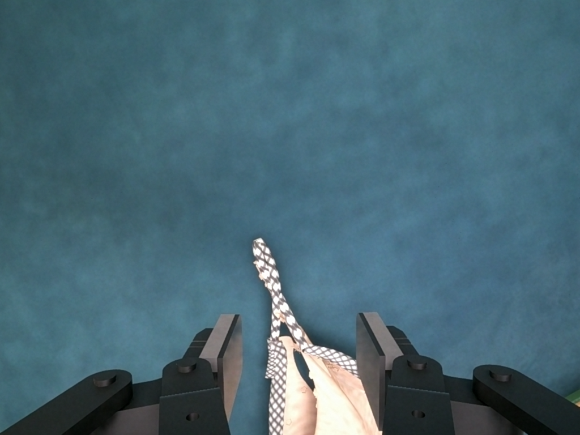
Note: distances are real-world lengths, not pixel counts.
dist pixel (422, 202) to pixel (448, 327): 7 centimeters
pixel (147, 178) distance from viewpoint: 20 centimeters
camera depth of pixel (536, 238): 21 centimeters
